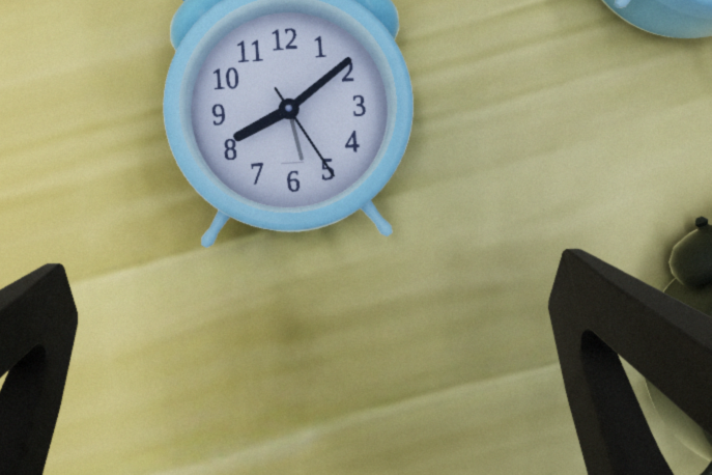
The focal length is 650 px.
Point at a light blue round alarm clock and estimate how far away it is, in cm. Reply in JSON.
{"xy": [244, 122], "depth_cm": 22.2}
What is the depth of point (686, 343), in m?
0.08
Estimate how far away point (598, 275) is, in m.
0.10
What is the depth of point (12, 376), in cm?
10.8
